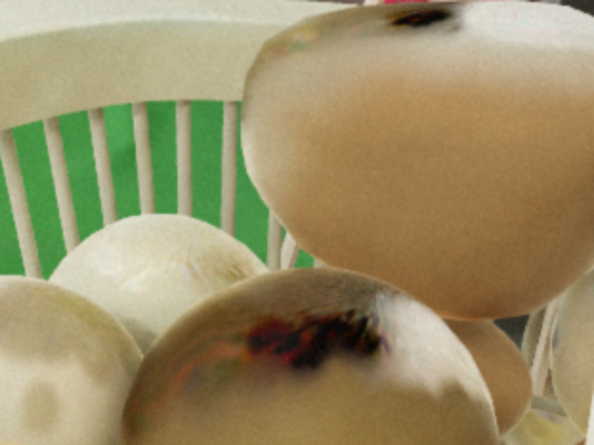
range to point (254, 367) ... 0.138 m
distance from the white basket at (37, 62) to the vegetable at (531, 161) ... 0.091 m
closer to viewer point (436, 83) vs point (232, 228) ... Point (436, 83)
